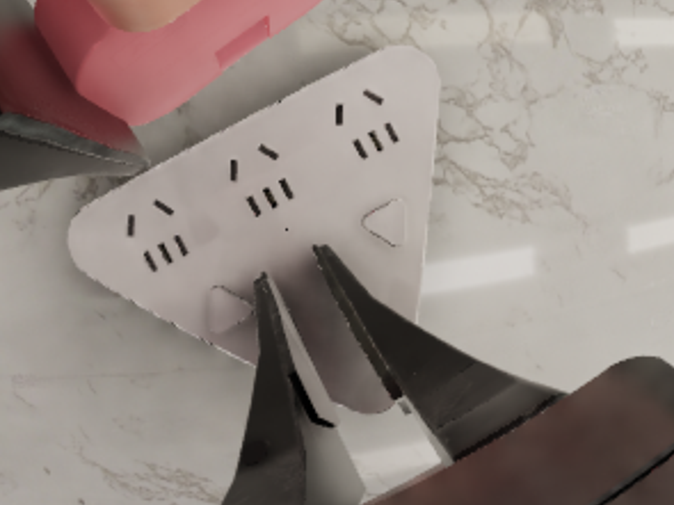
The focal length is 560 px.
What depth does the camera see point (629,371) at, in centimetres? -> 3.9
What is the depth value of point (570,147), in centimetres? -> 24.5
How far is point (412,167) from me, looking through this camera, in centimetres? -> 19.5
